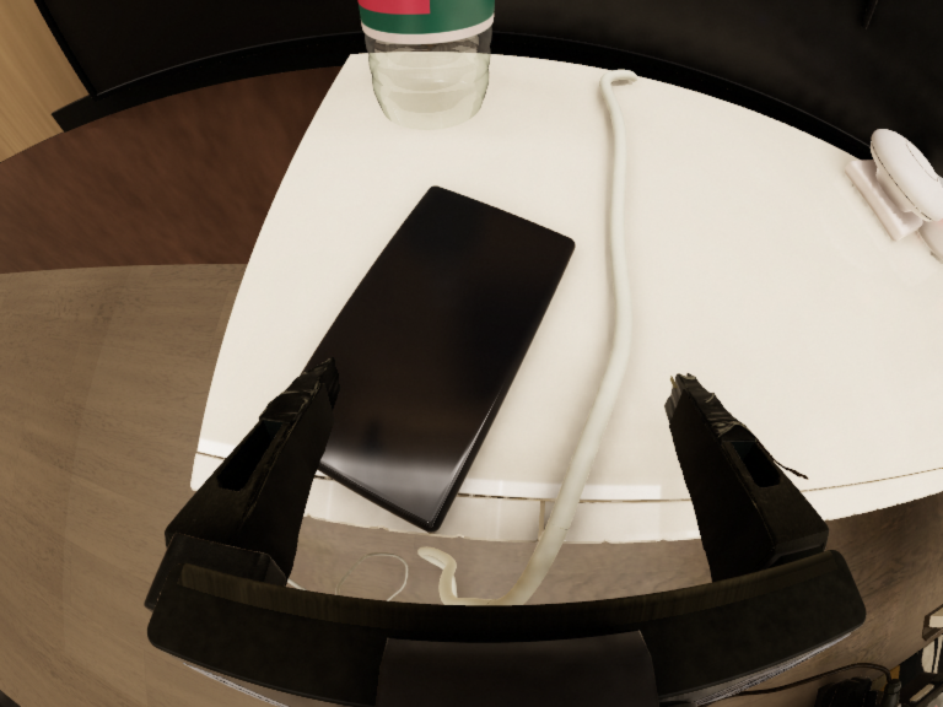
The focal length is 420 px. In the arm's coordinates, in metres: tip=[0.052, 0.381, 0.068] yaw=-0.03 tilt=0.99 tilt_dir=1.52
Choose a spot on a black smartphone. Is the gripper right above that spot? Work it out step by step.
Black smartphone: pixel (434, 281)
Spot straight below the gripper: (496, 403)
Offset right in the picture ~ -0.026 m
Offset up in the picture ~ 0.050 m
Picture right, in the arm's axes = (cos(yaw), sin(yaw)) = (cos(-0.03), sin(-0.03)) = (1.000, -0.030)
Picture up, in the arm's axes = (-sin(yaw), cos(yaw)) = (0.030, 1.000)
Move = offset right * picture right + offset up * picture up = -0.026 * (1.000, -0.030) + 0.050 * (0.030, 1.000) = (-0.024, 0.051) m
Goal = tip + move = (0.052, 0.381) + (-0.024, 0.051) = (0.028, 0.432) m
Distance to move = sqrt((-0.024)**2 + 0.051**2) = 0.056 m
Lined up (within 0.02 m)? 0.056 >= 0.02, so no
